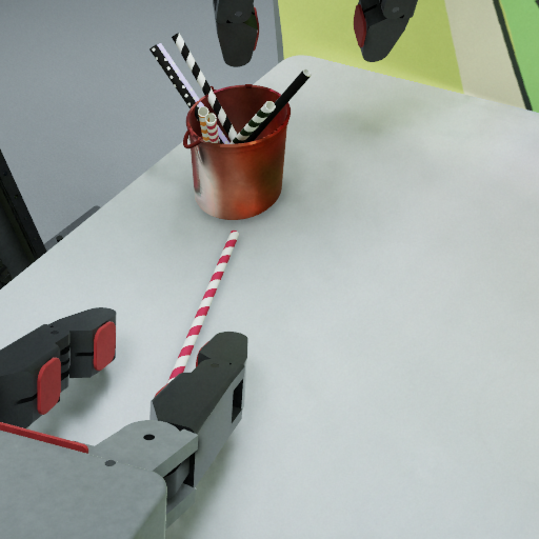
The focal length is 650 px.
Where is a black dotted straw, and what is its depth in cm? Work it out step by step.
Position in the image: (164, 65)
Edge pixels: (152, 46), (192, 105)
Size in the image = √((192 - 152)² + (105 - 46)²) = 71 px
Actual size ≈ 7.0 cm
Depth = focal length × actual size / size in the image = 650 × 7.0 / 71 = 64.1 cm
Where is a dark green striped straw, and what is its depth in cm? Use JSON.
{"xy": [250, 125], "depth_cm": 57.4}
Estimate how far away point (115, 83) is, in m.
2.342
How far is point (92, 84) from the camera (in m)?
2.356
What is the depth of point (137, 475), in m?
0.307
